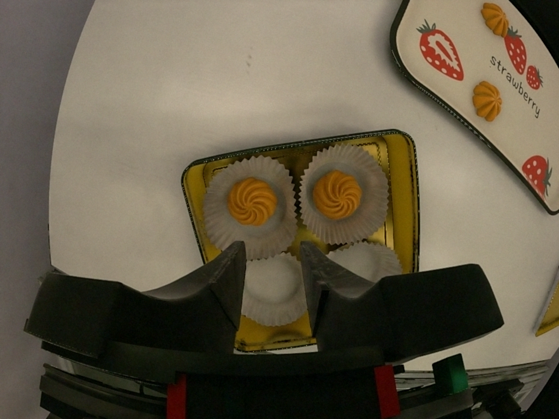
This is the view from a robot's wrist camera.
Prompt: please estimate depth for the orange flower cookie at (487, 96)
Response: 18.6cm

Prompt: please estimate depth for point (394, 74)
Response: 20.3cm

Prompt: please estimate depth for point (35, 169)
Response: 23.2cm

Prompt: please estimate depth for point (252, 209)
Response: 21.1cm

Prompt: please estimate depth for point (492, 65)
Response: 18.9cm

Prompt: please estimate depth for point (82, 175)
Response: 22.7cm

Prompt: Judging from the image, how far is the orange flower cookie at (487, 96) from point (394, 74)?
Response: 10.6cm

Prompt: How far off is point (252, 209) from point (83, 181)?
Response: 19.7cm

